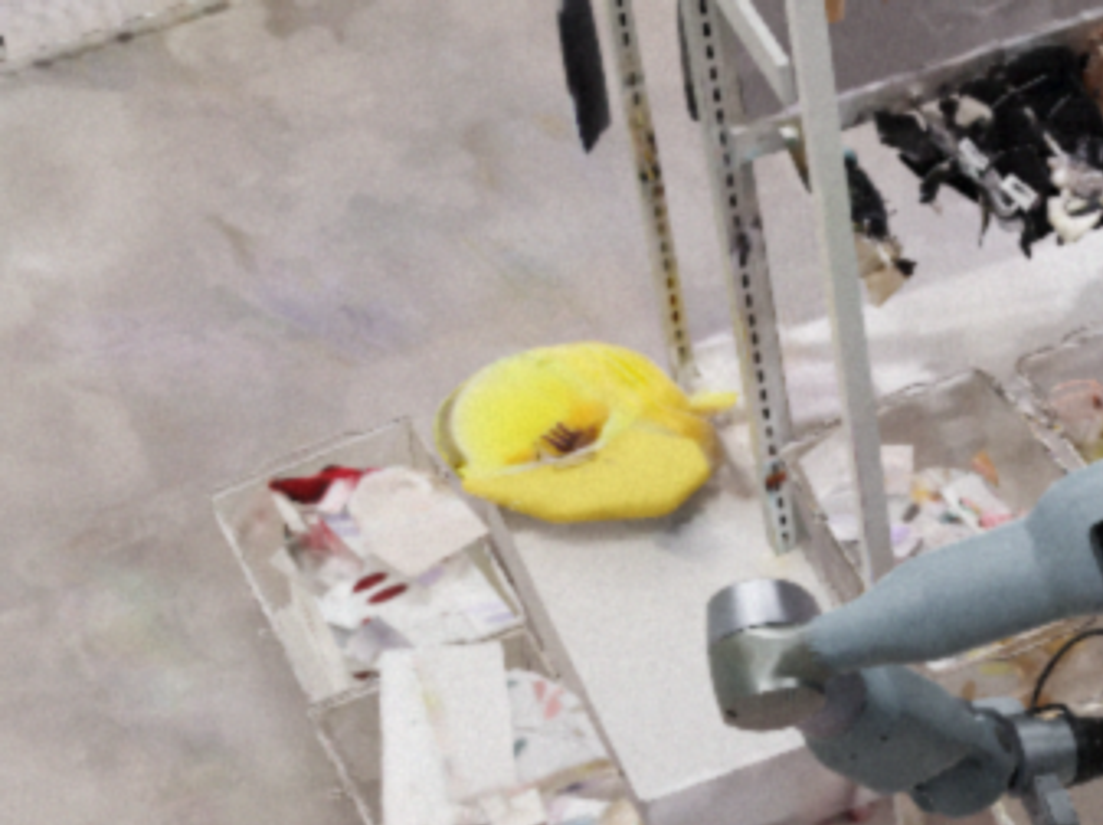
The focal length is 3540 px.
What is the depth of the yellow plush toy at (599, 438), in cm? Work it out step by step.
Real size ~ 30.0 cm
Edges: (455, 390), (709, 475)
Apparent size = sqrt((709 - 455)**2 + (475 - 390)**2) = 268 px
Distance = focal length * real size / apparent size = 3540 * 30.0 / 268 = 396.3 cm
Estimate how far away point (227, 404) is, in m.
4.13
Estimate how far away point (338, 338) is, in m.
4.19
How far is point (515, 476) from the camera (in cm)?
375.3
